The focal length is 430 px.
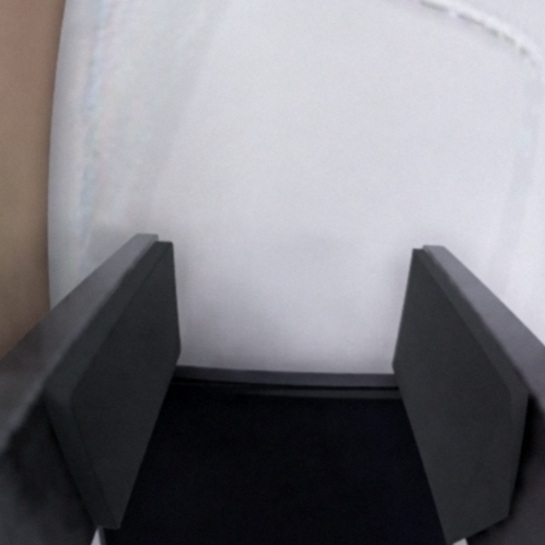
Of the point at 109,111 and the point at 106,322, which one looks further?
the point at 109,111

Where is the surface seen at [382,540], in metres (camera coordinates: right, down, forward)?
(0.022, 0.055, 0.075)

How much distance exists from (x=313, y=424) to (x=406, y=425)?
0.017m

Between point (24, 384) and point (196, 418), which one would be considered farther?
point (196, 418)

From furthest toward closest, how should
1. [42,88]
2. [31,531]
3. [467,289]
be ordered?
[42,88] → [467,289] → [31,531]

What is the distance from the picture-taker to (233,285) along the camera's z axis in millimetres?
87

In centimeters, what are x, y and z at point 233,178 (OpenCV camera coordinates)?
(-0.8, -1.9, 8.7)

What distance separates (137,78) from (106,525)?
0.087 m

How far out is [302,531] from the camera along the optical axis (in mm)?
75

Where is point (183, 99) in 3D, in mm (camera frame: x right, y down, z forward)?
(-19, -37, 87)

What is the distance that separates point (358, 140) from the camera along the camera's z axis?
0.282 feet

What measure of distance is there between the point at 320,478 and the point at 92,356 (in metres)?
0.053

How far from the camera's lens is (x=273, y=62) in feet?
0.283

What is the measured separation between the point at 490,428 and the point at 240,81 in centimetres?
8.0

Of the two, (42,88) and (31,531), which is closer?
(31,531)

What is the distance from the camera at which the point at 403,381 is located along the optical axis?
2.79 inches

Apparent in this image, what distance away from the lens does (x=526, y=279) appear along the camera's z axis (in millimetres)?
85

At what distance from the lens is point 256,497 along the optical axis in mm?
75

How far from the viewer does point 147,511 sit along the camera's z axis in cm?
7.6

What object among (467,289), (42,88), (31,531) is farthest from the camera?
(42,88)

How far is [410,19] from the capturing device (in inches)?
3.34

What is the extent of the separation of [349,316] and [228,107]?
51 millimetres
